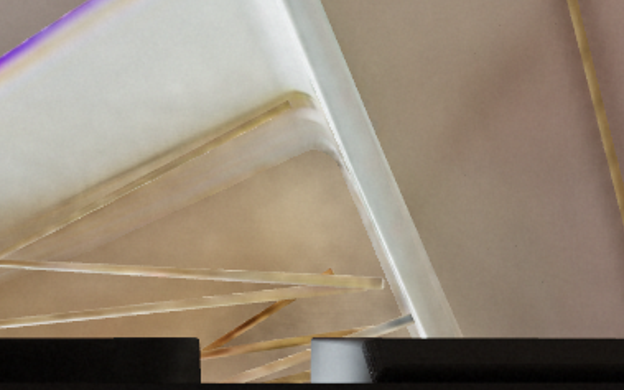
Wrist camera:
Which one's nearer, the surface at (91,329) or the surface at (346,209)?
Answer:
surface at (346,209)
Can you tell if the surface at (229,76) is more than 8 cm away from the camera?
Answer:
yes
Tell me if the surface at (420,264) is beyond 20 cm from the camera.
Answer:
no
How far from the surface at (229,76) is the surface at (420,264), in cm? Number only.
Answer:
7.0
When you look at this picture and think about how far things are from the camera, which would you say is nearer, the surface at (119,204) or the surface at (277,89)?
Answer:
surface at (277,89)
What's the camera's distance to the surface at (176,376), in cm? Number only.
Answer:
8.7
